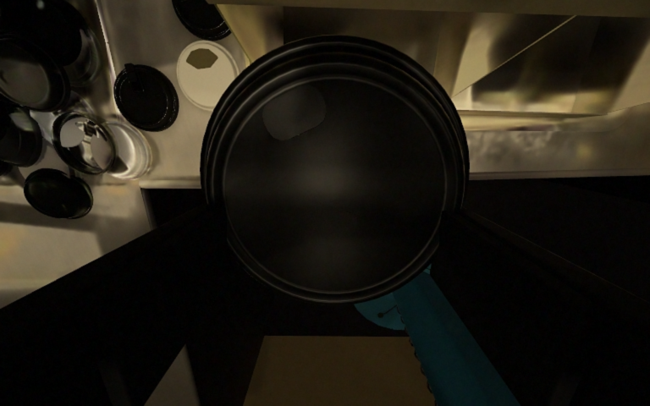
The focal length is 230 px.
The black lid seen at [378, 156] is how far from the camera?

6.3 centimeters

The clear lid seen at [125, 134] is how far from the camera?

34.4 centimeters

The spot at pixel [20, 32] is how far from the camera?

29.9 centimeters

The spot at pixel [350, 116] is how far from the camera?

6.0 centimeters

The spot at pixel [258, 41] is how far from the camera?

20.1 centimeters

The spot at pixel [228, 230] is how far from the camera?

7.0 centimeters

